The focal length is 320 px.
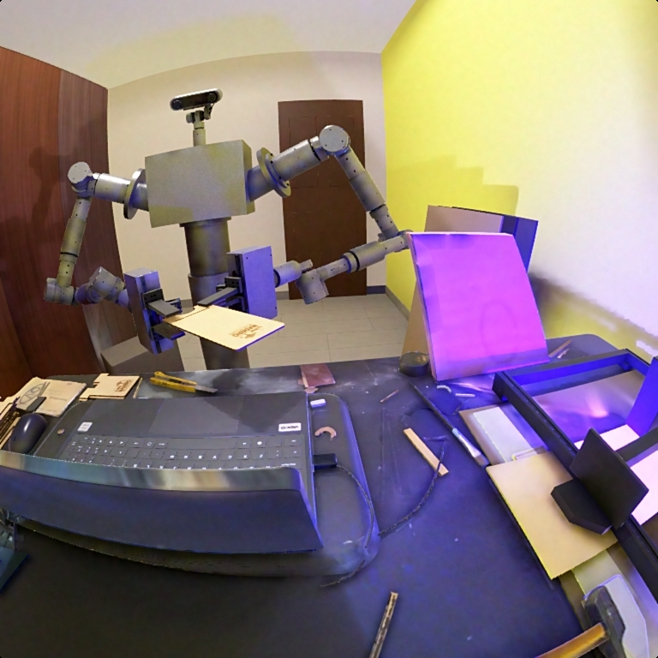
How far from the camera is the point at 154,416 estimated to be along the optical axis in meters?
0.389

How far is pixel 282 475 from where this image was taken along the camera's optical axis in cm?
6.1

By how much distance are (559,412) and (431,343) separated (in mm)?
238

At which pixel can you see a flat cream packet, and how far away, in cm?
[57,399], 44.4 cm

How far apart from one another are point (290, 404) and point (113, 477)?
365 mm

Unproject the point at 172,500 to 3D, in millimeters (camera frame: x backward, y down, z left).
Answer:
(-64, 42, 38)

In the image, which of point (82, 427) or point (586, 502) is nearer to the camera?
point (586, 502)

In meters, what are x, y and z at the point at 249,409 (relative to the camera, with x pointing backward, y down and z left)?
(-0.407, 0.108, 0.105)

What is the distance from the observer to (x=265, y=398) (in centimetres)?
42.9

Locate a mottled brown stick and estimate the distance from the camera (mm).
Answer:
(391, 600), 195 mm

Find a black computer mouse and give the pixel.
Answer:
(33, 429)

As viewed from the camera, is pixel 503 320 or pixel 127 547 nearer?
pixel 127 547

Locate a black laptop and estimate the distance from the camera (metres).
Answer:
[135, 494], 0.060 metres

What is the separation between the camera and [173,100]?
2.242 feet

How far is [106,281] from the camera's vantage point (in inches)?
22.62

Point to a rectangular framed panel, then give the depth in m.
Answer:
[576, 416], 0.373 m

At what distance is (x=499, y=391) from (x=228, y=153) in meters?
0.837

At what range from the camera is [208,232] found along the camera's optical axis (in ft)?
2.781

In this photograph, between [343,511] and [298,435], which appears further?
[298,435]

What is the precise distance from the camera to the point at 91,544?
0.685ft

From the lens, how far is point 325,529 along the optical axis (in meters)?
0.259

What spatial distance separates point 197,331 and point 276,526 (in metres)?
0.357
